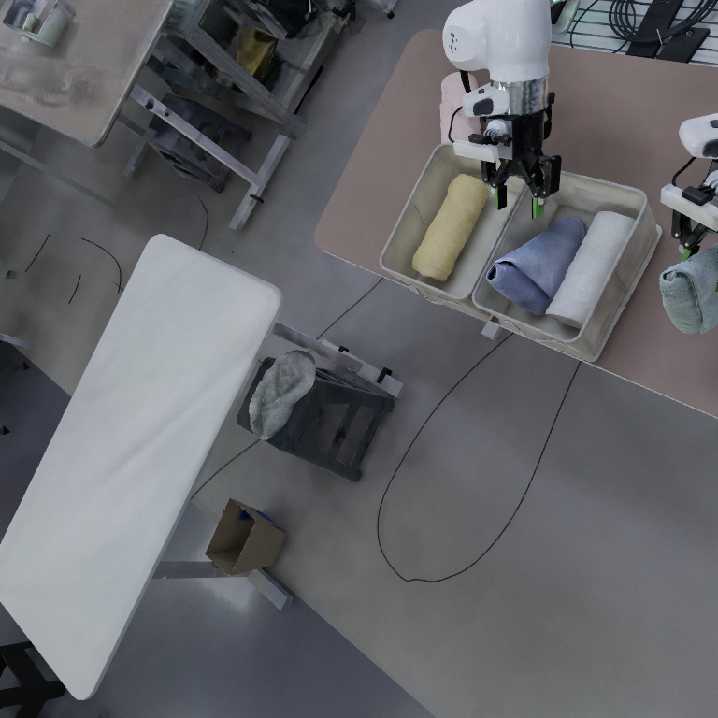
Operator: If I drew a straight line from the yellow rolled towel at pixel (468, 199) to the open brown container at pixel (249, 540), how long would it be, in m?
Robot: Approximately 1.48 metres
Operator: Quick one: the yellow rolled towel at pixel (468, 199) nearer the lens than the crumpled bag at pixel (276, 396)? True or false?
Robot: True
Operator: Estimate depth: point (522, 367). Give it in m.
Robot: Approximately 2.25 metres
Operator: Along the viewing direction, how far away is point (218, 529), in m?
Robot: Approximately 2.42 metres
